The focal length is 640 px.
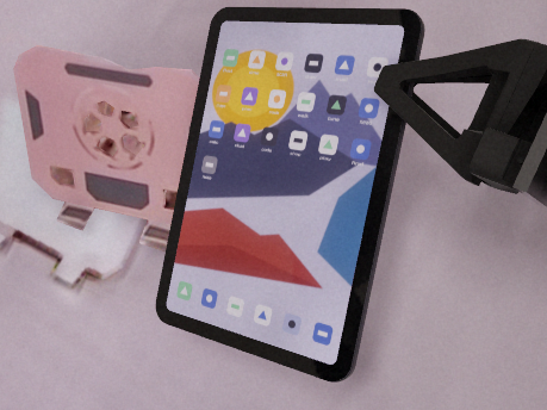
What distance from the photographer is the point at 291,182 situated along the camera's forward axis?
0.365m

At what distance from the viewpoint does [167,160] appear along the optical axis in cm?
45.1

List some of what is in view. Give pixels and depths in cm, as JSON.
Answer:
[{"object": "small tablet", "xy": [293, 162], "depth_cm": 36.6}]

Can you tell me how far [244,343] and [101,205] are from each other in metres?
0.184

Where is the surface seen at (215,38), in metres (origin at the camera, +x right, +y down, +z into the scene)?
(-0.037, -0.104, 0.403)

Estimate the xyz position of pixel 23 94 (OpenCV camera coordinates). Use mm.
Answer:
(-181, -80, 459)

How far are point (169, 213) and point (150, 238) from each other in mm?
23

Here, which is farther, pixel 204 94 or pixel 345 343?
pixel 204 94

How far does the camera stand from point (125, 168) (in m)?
0.465

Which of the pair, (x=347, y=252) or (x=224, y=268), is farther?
(x=224, y=268)

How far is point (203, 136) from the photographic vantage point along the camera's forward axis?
0.400 m

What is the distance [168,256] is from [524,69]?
0.233 metres

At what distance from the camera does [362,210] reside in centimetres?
34.2

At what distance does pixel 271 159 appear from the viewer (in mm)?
374

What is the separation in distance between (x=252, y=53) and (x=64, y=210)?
8.24 inches

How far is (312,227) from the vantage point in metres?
0.356

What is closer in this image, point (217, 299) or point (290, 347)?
point (290, 347)

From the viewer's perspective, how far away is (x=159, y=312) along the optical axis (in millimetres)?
404
